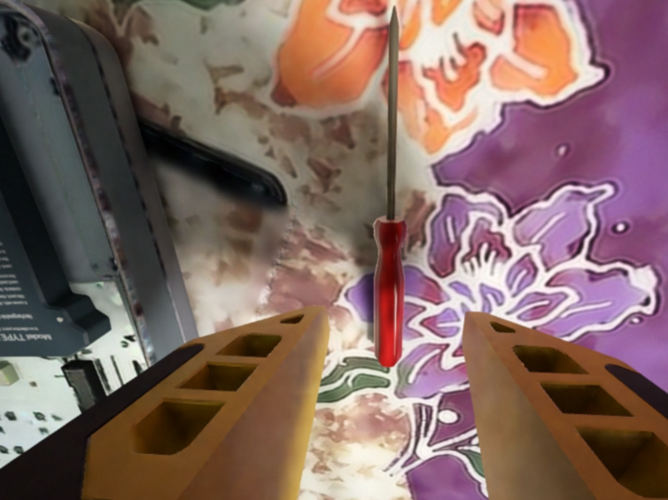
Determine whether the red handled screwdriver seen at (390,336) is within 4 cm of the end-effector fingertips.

yes

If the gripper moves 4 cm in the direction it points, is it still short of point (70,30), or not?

no

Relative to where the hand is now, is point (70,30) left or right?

The answer is left.

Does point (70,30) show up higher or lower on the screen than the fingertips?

Point (70,30) is higher in the shot.

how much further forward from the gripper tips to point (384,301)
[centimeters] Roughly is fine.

Something like 1 cm.

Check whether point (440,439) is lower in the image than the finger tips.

Yes.

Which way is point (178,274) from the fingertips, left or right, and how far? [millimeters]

82 mm left or so.

